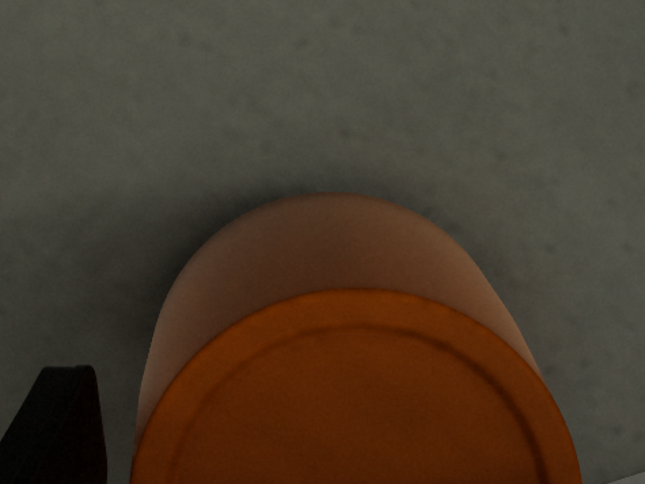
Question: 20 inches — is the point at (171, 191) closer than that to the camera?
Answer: Yes.

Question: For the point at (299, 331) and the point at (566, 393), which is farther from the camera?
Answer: The point at (566, 393).

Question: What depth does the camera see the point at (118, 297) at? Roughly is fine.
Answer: 7 inches.

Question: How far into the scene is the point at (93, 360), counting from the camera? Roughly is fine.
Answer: 7 inches.

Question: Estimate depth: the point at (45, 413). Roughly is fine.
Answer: 4 inches.

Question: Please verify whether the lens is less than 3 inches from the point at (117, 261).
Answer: No.

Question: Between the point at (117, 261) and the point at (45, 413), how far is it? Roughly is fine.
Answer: 3 inches.

